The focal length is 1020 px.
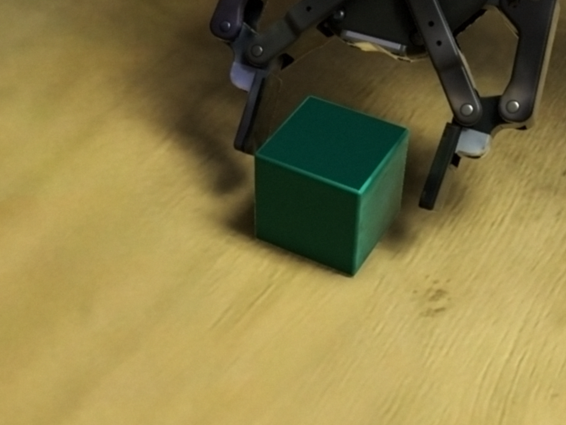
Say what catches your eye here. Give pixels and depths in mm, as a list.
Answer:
- green cube (320, 183): 422 mm

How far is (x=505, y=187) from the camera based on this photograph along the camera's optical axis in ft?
1.624

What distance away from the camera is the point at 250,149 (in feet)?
1.522

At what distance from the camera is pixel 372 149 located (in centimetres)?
43.5

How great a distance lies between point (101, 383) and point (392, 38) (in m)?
0.189

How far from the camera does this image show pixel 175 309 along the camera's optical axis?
43.4cm

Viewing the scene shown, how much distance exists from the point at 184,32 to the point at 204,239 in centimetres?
17.4

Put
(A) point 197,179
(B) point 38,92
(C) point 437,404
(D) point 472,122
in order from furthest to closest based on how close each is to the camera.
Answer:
1. (B) point 38,92
2. (A) point 197,179
3. (D) point 472,122
4. (C) point 437,404

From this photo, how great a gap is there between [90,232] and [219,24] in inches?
4.37

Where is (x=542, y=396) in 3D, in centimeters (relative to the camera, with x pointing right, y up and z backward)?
(10.4, -7.3, -40.1)

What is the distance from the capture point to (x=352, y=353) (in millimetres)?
416

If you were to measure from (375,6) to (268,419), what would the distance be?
18.3cm

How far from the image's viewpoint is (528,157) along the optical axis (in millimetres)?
513

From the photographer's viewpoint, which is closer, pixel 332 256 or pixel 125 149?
pixel 332 256

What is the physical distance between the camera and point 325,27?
0.474 m

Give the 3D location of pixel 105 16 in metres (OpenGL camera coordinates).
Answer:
(-0.103, 0.115, -0.605)

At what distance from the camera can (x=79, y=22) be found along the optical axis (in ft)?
1.964

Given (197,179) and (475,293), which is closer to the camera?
(475,293)
